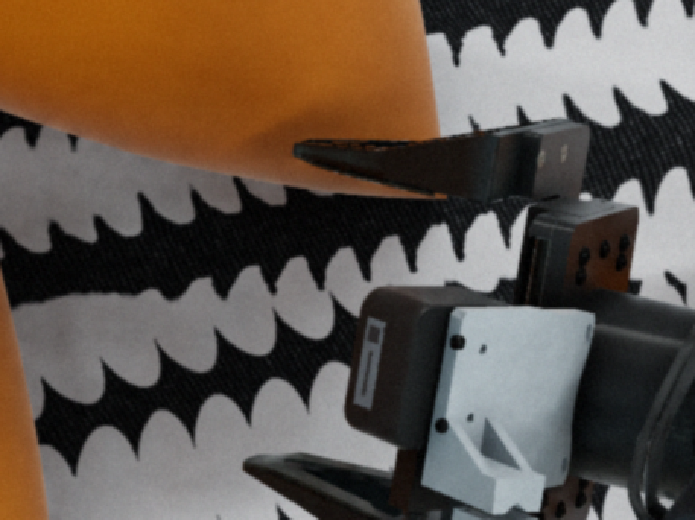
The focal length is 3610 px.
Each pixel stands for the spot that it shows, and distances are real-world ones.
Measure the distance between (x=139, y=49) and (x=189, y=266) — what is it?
0.24 meters

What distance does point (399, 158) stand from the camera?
1076 millimetres

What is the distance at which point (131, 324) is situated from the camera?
128.4cm

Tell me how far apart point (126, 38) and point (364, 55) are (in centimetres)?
14.7

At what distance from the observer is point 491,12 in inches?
51.39

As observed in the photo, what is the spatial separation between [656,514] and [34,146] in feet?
1.26

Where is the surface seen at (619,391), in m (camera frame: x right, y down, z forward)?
(0.079, 0.038, 1.051)

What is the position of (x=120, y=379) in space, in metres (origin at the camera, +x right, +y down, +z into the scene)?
(-0.080, 0.042, 1.278)

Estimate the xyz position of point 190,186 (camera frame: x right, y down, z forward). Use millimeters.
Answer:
(-56, -26, 1291)

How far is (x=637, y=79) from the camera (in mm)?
1295

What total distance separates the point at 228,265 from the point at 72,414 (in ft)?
0.25

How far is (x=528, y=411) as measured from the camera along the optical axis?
102.4 cm

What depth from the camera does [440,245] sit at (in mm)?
1286

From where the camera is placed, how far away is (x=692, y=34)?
130.6 centimetres

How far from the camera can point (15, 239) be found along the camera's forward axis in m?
1.30

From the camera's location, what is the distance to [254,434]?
1270 mm
